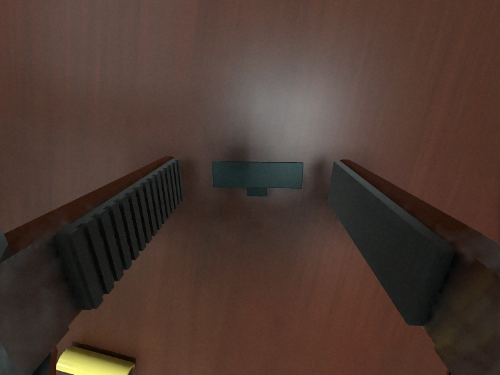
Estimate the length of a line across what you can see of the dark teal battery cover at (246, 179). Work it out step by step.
Physical size ~ 5.3 cm
Opposite edges: (213, 179), (302, 179)
Size in the image = 302 - 213 = 89 px
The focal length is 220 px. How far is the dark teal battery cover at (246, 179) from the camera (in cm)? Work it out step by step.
Distance from the camera = focal length * physical size / size in the image = 220 * 5.3 / 89 = 13.1 cm
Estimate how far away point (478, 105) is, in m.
0.120
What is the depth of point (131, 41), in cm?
12.2
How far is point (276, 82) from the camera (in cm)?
12.2
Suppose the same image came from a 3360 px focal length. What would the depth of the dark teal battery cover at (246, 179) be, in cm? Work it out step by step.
Distance from the camera = focal length * physical size / size in the image = 3360 * 5.3 / 89 = 200.1 cm
